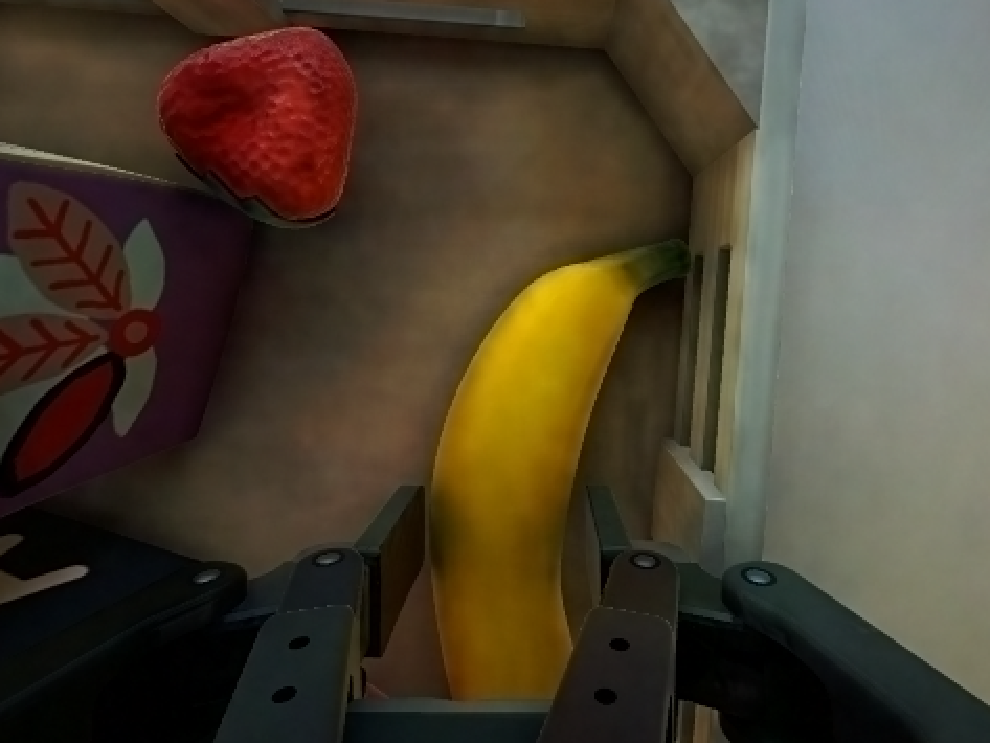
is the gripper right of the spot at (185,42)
yes

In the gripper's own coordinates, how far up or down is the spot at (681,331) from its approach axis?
up by 4.9 centimetres

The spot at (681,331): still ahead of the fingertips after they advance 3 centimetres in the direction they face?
no

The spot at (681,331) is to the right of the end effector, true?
yes

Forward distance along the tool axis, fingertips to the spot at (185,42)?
2.1 centimetres

